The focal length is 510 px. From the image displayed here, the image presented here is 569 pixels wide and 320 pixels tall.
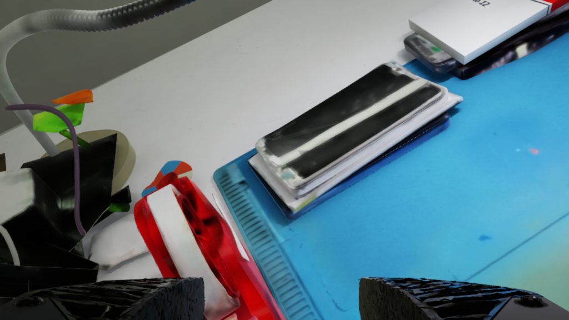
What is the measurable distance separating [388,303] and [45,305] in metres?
0.069

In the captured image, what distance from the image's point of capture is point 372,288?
0.420 feet

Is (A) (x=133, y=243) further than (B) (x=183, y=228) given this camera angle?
Yes

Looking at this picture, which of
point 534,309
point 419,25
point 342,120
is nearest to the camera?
point 534,309

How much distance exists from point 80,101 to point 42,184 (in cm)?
9.6

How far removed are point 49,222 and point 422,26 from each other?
0.379 metres

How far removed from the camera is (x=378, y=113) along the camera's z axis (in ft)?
1.450

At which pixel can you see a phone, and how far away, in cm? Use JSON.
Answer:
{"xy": [338, 131], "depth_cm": 44.2}

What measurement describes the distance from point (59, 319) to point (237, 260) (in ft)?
0.786

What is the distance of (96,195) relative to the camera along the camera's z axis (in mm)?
455

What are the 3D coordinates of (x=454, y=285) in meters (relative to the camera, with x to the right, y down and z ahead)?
(0.037, 0.028, 0.113)

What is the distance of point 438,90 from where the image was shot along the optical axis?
436 millimetres

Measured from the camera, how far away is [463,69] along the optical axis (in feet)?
1.528

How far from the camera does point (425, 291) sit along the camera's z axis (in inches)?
4.08

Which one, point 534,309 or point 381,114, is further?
point 381,114

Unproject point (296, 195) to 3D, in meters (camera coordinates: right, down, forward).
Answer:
(0.010, 0.029, 0.419)

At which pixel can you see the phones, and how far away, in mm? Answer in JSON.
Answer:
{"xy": [561, 24], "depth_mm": 467}

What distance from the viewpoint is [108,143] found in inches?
20.22

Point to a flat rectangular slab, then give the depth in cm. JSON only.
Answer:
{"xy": [290, 200], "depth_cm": 41.7}

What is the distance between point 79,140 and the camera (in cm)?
41.4
